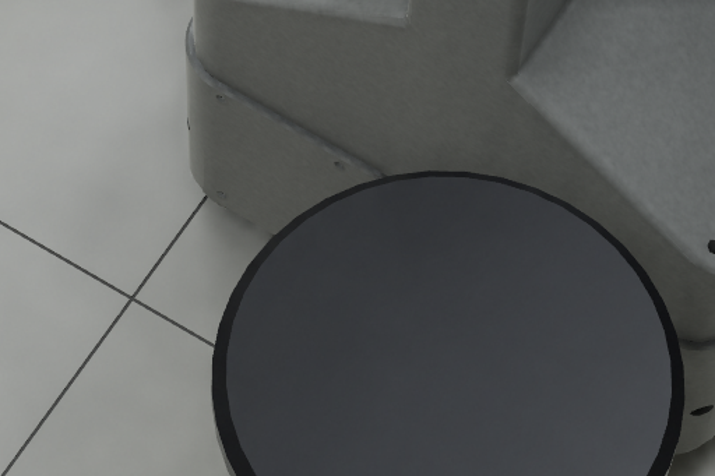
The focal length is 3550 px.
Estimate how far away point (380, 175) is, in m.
2.707
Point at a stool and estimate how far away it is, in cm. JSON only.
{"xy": [388, 370], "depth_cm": 238.8}
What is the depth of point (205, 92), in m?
2.758
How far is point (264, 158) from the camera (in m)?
2.790
